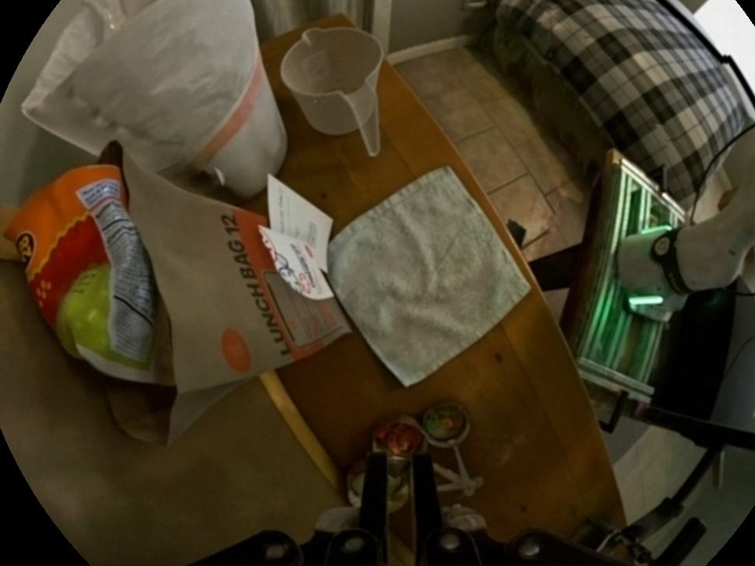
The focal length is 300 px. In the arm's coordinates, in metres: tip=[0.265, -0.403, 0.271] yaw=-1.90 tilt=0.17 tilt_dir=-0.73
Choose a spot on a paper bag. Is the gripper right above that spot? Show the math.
Paper bag: at (238, 307)
Spot straight below the gripper: (384, 354)
Error right in the image ≈ -0.096 m
Error up in the image ≈ 0.060 m
Image right, in the arm's axes = (cos(yaw), sin(yaw)) = (cos(-1.90), sin(-1.90)) = (-0.323, -0.946)
Image up, in the arm's axes = (-sin(yaw), cos(yaw)) = (0.946, -0.323)
Move = error right · image right + error up · image up = -0.096 · (-0.323, -0.946) + 0.060 · (0.946, -0.323) = (0.088, 0.071) m
Target = tip + move = (0.265, -0.403) + (0.088, 0.071) = (0.353, -0.332) m
Length of the move = √(0.088² + 0.071²) = 0.113 m
Lined up (within 0.02 m)? 0.113 ≥ 0.02, so no
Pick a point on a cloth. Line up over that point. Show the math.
Cloth: at (422, 254)
Spot straight below the gripper: (384, 354)
Error right in the image ≈ 0.051 m
Error up in the image ≈ 0.130 m
Image right, in the arm's axes = (cos(yaw), sin(yaw)) = (cos(-1.90), sin(-1.90)) = (-0.323, -0.946)
Image up, in the arm's axes = (-sin(yaw), cos(yaw)) = (0.946, -0.323)
Move = error right · image right + error up · image up = 0.051 · (-0.323, -0.946) + 0.130 · (0.946, -0.323) = (0.107, -0.090) m
Target = tip + move = (0.265, -0.403) + (0.107, -0.090) = (0.372, -0.493) m
Length of the move = √(0.107² + (-0.090)²) = 0.140 m
Lined up before moving (within 0.02 m)? 0.140 ≥ 0.02, so no
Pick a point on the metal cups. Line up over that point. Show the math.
Metal cups: at (441, 436)
Spot straight below the gripper: (384, 354)
Error right in the image ≈ 0.076 m
Error up in the image ≈ -0.120 m
Image right, in the arm's axes = (cos(yaw), sin(yaw)) = (cos(-1.90), sin(-1.90)) = (-0.323, -0.946)
Image up, in the arm's axes = (-sin(yaw), cos(yaw)) = (0.946, -0.323)
Move = error right · image right + error up · image up = 0.076 · (-0.323, -0.946) + (-0.120) · (0.946, -0.323) = (-0.138, -0.033) m
Target = tip + move = (0.265, -0.403) + (-0.138, -0.033) = (0.127, -0.436) m
Length of the move = √((-0.138)² + (-0.033)²) = 0.142 m
Lined up before moving (within 0.02 m)? 0.142 ≥ 0.02, so no
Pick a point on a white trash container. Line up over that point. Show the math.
White trash container: at (166, 44)
Spot straight below the gripper: (384, 354)
Error right in the image ≈ -0.140 m
Error up in the image ≈ 0.209 m
Image right, in the arm's axes = (cos(yaw), sin(yaw)) = (cos(-1.90), sin(-1.90)) = (-0.323, -0.946)
Image up, in the arm's axes = (-sin(yaw), cos(yaw)) = (0.946, -0.323)
Move = error right · image right + error up · image up = -0.140 · (-0.323, -0.946) + 0.209 · (0.946, -0.323) = (0.243, 0.065) m
Target = tip + move = (0.265, -0.403) + (0.243, 0.065) = (0.508, -0.338) m
Length of the move = √(0.243² + 0.065²) = 0.252 m
Lined up before moving (within 0.02 m)? 0.252 ≥ 0.02, so no
